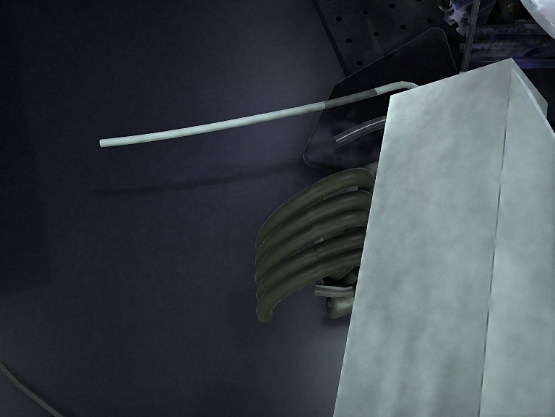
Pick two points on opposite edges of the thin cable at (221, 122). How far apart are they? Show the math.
Real size ≈ 22.8 cm
Endpoints: (100, 146), (417, 84)
Size in pixels = √((417 − 100)² + (146 − 84)²) = 323 px
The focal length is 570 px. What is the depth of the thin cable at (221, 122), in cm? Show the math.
Distance from the camera = focal length × real size / size in pixels = 570 × 22.8 / 323 = 40.2 cm
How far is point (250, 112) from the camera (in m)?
0.473
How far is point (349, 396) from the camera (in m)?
0.133
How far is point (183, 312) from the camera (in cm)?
40.2
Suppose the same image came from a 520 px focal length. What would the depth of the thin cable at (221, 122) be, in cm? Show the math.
Distance from the camera = focal length × real size / size in pixels = 520 × 22.8 / 323 = 36.7 cm
